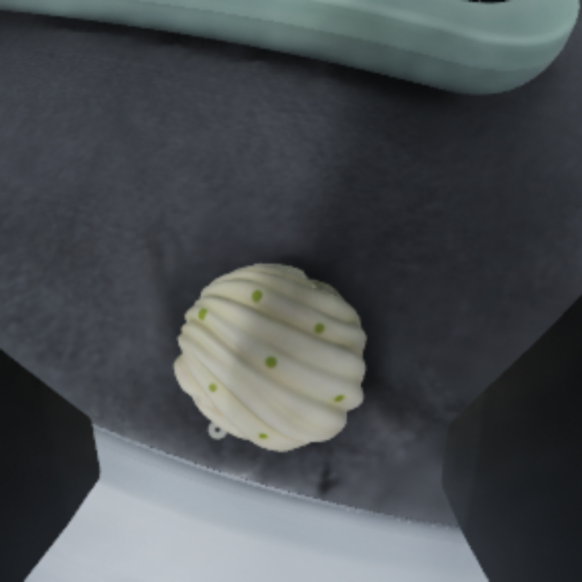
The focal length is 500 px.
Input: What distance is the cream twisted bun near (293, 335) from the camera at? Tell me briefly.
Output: 5.0 in, roughly.
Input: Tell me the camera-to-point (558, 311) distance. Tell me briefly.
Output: Approximately 6.5 in.
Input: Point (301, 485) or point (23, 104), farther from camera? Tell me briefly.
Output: Point (23, 104).
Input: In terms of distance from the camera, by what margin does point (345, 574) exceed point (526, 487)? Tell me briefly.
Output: by 3.8 in
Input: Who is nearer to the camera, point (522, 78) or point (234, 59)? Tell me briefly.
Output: Point (522, 78), by the look of it.
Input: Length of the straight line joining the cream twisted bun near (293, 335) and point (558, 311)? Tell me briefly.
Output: Estimated: 4.1 in.
